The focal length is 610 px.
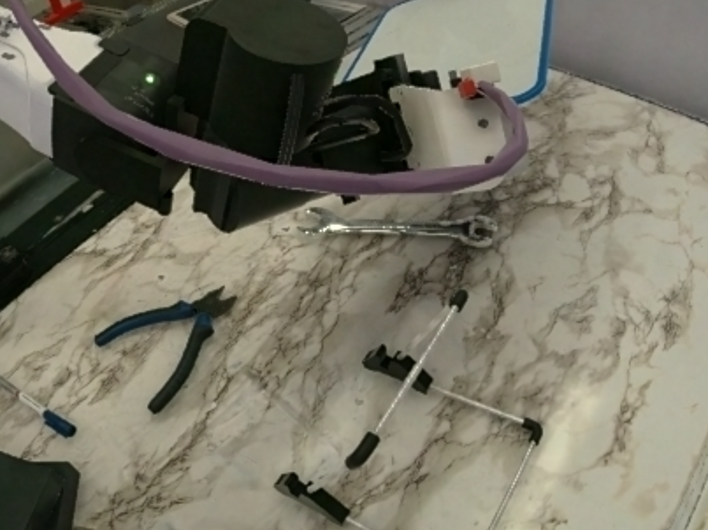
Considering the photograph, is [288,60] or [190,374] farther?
[190,374]

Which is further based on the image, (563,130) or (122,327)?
(563,130)

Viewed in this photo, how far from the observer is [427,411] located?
52.2 cm

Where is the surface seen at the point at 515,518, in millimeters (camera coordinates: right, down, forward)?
(129, 200, 445)

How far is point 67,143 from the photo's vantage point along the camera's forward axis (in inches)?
12.30

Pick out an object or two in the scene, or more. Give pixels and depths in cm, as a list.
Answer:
- stand (327, 502): 44.7 cm
- silver wrench (371, 225): 67.9 cm
- pliers (132, 322): 60.3 cm

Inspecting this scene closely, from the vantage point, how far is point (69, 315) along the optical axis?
0.636m

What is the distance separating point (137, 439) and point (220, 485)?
96 millimetres

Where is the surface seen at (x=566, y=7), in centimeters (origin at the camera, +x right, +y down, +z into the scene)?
(34.1, -41.3, 88.4)

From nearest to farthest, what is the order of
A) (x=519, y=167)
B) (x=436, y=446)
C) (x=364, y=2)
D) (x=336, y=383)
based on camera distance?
(x=519, y=167) → (x=436, y=446) → (x=336, y=383) → (x=364, y=2)

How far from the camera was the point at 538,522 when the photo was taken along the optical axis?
0.441 metres

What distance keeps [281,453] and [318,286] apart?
0.627 feet

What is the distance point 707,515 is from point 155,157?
1.647 ft

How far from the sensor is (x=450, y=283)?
62.2 cm

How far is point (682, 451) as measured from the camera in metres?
0.464

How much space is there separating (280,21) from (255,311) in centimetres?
39.4

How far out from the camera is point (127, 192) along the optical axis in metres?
0.319

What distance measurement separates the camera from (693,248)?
626 mm
